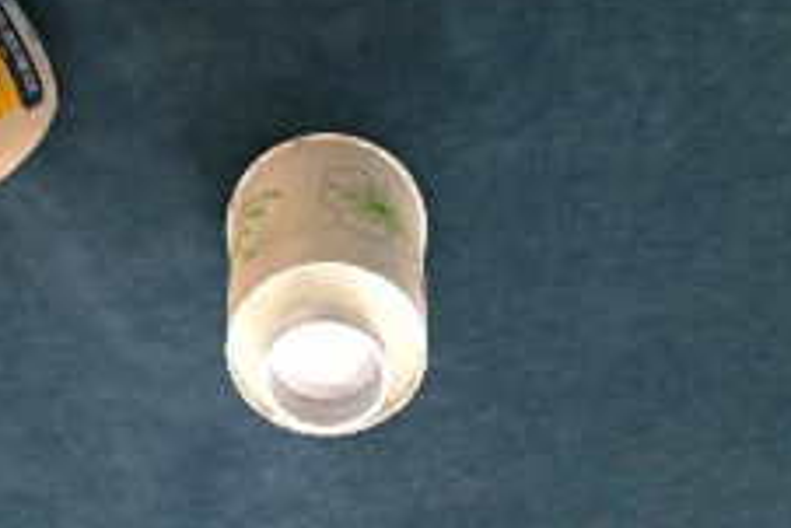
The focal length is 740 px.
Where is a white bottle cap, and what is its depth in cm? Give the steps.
Pixel: (330, 393)
Opposite edges: (263, 367), (388, 367)
Apparent span = 388 − 263 = 125 px
Physical span ≈ 3.3 cm
Distance from the camera = focal length × physical span ÷ apparent span = 740 × 3.3 ÷ 125 = 19.5 cm
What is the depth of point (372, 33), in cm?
24.4
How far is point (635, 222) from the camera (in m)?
0.272
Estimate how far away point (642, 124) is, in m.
0.257
